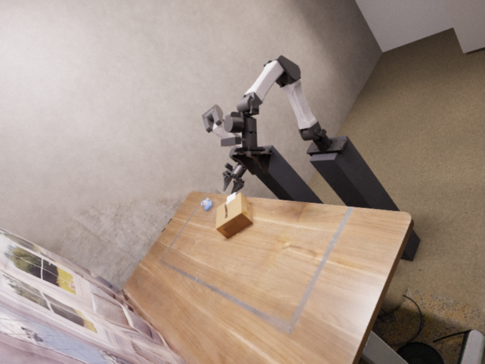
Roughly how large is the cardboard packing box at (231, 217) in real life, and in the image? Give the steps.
Real size: about 20.6 cm
Edge pixels: (216, 227), (251, 204)
Apparent size = sqrt((251 - 216)^2 + (227 - 204)^2) = 42 px
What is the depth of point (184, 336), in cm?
126.6
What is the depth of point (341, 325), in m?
0.871
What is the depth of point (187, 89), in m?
2.135
